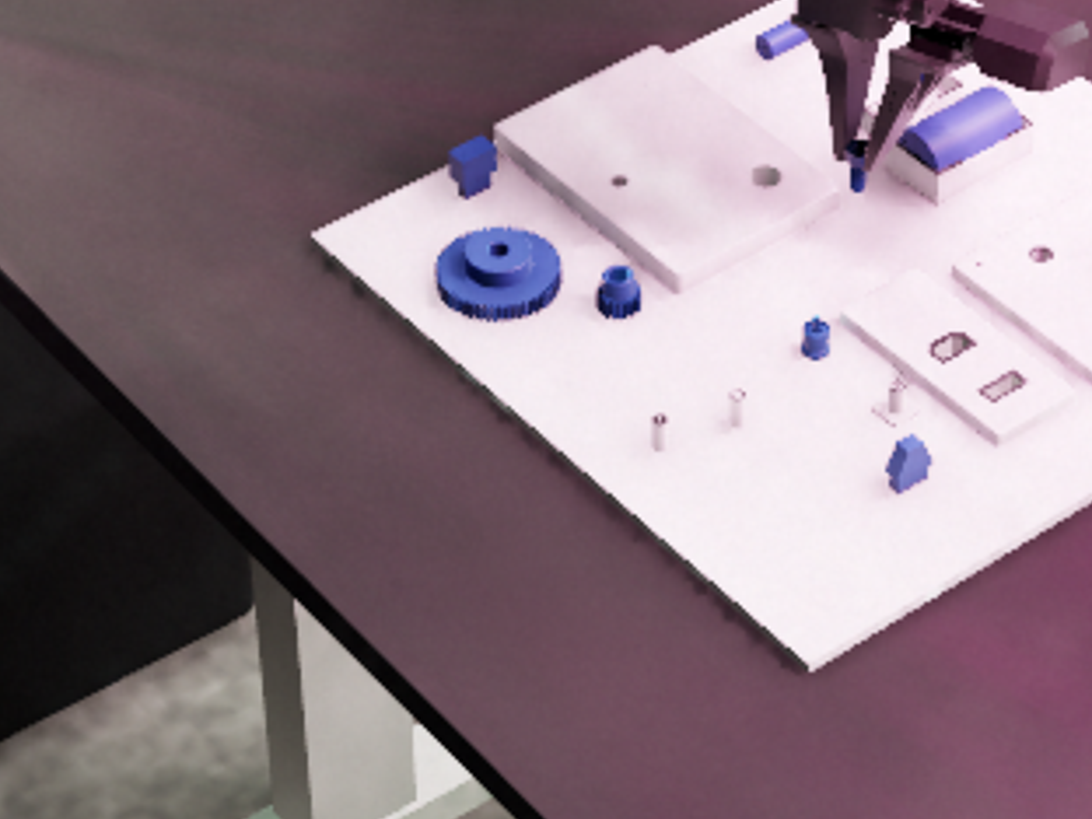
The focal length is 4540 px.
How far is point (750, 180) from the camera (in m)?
2.284
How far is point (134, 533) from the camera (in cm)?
303.9
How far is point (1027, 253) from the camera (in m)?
2.245
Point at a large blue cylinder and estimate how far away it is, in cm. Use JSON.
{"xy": [978, 113], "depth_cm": 229.1}
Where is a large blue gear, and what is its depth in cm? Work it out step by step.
Pixel: (495, 260)
Opposite edges: (434, 273), (562, 273)
Apparent span = 562 - 434 = 128 px
Real span: about 6.2 cm
Distance from the camera = focal length * real span / apparent span = 4540 * 6.2 / 128 = 219.9 cm
